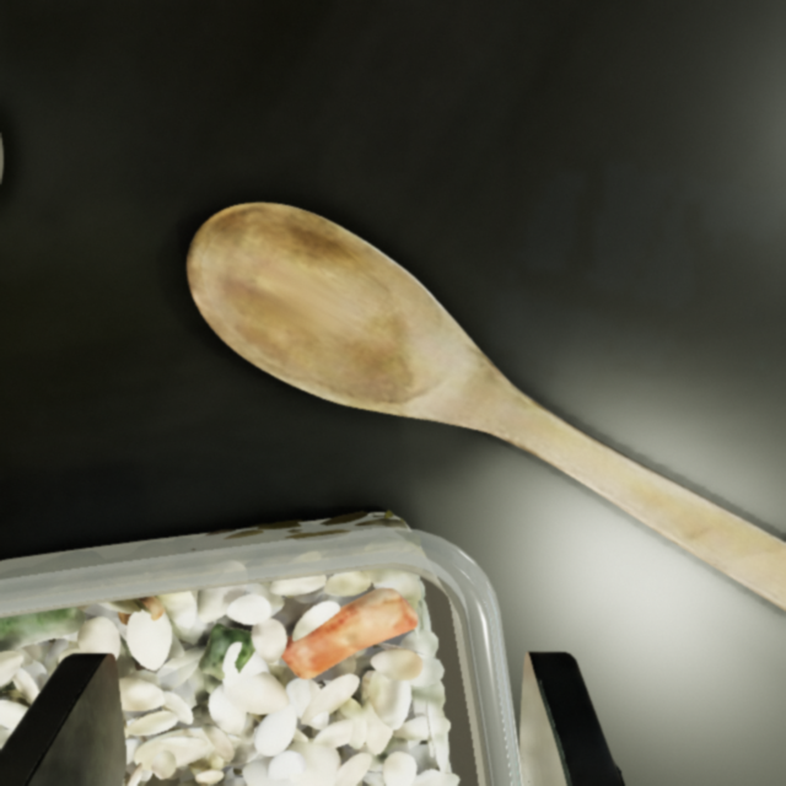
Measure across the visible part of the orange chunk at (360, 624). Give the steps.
Physical span: about 3.8 cm
Endpoints: (285, 661), (408, 602)
Span in the image = sqrt((408 - 285)^2 + (661 - 602)^2) = 136 px
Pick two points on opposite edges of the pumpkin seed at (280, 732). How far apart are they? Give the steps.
Physical span: about 1.0 cm
Endpoints: (263, 719), (291, 740)
Span in the image = sqrt((291 - 263)^2 + (740 - 719)^2) = 35 px
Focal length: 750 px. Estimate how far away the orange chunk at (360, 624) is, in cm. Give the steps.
Depth = focal length * physical span / span in the image = 750 * 3.8 / 136 = 21.0 cm
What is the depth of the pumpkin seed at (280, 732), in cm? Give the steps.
Depth = focal length * physical span / span in the image = 750 * 1.0 / 35 = 21.4 cm
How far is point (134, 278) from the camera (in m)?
0.214
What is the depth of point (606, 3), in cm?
19.2
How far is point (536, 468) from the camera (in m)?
0.227
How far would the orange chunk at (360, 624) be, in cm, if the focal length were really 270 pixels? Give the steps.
Depth = focal length * physical span / span in the image = 270 * 3.8 / 136 = 7.5 cm
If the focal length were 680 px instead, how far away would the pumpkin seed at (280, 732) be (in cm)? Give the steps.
Depth = focal length * physical span / span in the image = 680 * 1.0 / 35 = 19.4 cm
